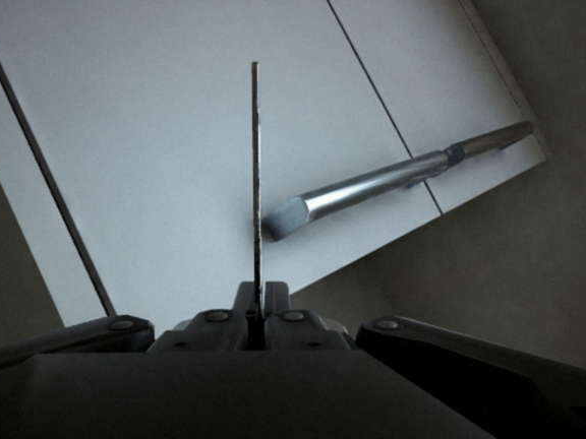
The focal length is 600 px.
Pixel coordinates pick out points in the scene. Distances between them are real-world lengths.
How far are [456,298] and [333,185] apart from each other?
0.59 m

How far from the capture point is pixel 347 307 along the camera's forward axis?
34.12 inches

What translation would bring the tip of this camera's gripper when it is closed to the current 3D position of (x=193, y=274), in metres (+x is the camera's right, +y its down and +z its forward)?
(-0.038, -0.002, 0.111)

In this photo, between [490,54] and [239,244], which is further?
[490,54]

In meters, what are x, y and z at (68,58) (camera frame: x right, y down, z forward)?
(-0.107, -0.077, 0.281)

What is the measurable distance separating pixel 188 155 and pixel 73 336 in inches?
8.16

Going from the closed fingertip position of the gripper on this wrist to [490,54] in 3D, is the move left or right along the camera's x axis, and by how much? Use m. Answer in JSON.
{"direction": "right", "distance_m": 0.247}

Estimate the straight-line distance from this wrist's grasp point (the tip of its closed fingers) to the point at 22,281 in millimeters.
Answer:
122

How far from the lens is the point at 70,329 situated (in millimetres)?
113

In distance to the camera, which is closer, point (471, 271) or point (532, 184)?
point (532, 184)

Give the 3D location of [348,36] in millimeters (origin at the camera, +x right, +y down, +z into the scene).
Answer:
(45, -150, 490)

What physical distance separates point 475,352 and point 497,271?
2.493ft

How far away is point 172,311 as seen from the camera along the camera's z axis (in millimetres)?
263

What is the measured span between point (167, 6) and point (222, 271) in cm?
16.5

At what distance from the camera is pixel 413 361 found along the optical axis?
0.355ft

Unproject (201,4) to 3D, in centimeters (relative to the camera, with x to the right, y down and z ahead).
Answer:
(-5.7, -13.4, 37.1)

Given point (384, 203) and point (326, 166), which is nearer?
point (326, 166)

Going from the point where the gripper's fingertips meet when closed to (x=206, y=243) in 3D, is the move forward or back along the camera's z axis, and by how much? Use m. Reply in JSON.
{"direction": "forward", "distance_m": 0.124}

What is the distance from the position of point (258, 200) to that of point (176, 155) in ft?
0.55

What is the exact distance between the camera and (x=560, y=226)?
2.486 feet

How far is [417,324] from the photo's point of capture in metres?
0.12

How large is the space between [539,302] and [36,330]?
703 mm

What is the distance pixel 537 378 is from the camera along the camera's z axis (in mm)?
92

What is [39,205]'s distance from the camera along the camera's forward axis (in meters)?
0.24

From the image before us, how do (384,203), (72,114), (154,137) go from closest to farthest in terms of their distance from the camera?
(72,114)
(154,137)
(384,203)

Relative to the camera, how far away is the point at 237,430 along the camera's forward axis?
25mm

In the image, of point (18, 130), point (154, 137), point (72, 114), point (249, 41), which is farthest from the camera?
point (249, 41)
